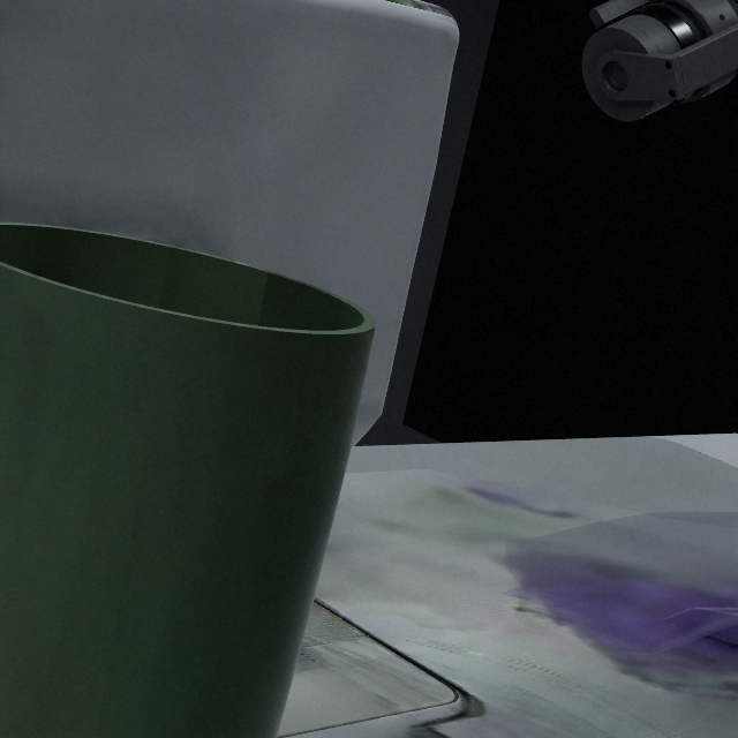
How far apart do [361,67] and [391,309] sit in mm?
87

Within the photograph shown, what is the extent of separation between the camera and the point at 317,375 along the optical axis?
322 millimetres

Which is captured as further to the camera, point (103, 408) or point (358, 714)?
point (358, 714)

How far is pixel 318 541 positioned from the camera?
0.344m

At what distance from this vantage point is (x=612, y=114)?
0.998 metres

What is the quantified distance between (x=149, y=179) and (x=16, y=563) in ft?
0.539

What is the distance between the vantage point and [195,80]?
0.451 meters

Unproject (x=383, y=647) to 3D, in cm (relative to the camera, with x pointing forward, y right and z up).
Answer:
(61.4, 0.6, -10.9)

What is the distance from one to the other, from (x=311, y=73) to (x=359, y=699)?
22.3cm

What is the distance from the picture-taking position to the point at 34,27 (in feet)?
1.341

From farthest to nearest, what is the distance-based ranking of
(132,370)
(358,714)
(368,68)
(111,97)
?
(358,714), (368,68), (111,97), (132,370)

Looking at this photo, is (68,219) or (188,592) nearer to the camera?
(188,592)

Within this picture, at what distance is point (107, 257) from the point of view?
1.261 ft

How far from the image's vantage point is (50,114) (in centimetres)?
42.0

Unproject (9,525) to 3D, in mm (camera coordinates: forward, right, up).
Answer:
(315, -72, -31)

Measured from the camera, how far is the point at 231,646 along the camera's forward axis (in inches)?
12.95

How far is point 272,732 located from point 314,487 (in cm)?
6.3

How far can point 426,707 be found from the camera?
0.569 m

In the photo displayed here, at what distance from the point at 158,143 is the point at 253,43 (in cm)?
4.3

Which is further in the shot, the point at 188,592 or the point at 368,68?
the point at 368,68

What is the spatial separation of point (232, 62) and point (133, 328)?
0.579ft

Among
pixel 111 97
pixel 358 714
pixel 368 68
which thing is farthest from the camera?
pixel 358 714

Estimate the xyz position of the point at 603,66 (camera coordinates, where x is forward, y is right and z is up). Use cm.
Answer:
(98.1, 14.6, 18.9)
